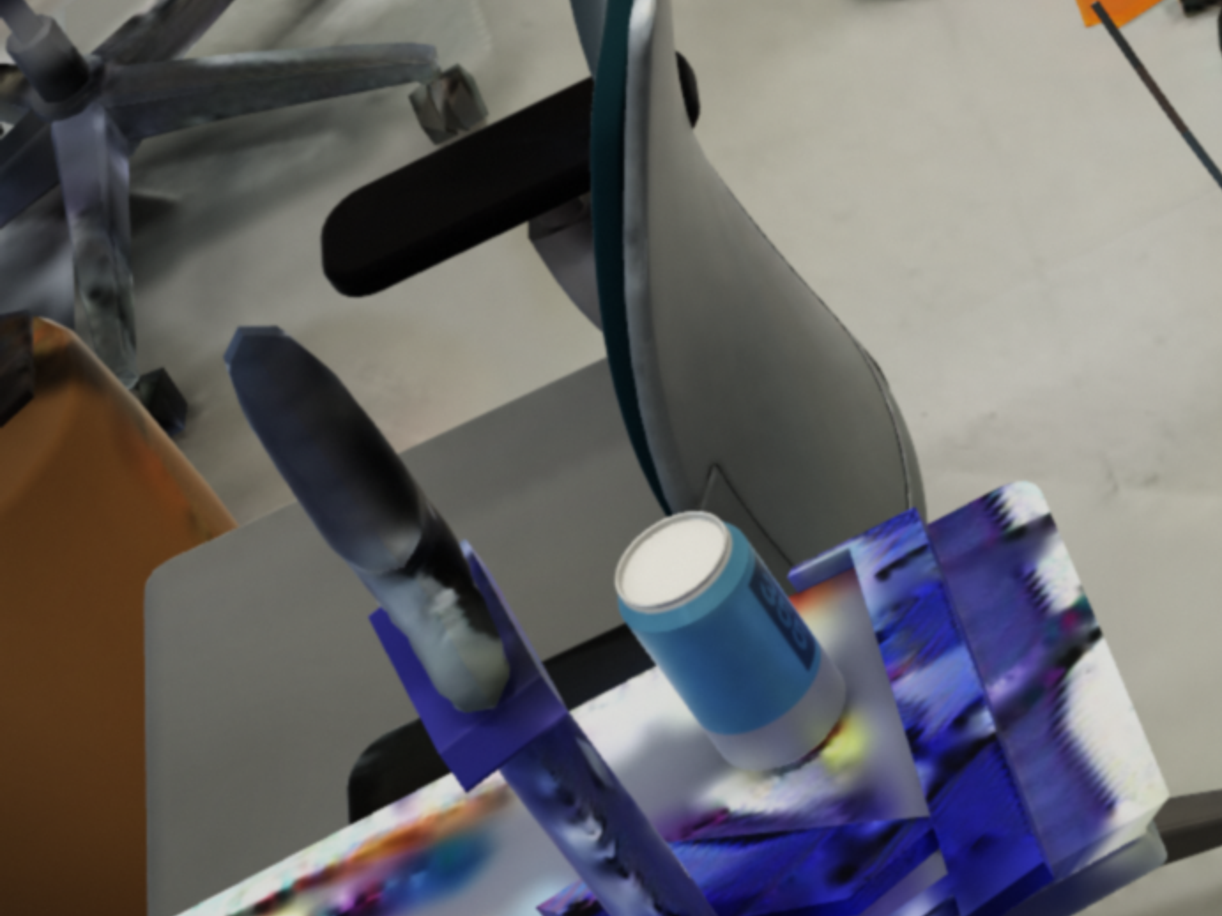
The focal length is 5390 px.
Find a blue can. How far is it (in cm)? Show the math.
Location: (752, 635)
Edge pixels: (648, 528), (809, 751)
Size in the image = sqrt((809 - 648)^2 + (751 - 528)^2) = 275 px
Actual size: about 14.4 cm
Distance = focal length * actual size / size in the image = 5390 * 14.4 / 275 = 282.2 cm
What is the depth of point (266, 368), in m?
2.52
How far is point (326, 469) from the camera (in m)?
2.53
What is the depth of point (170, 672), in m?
3.61
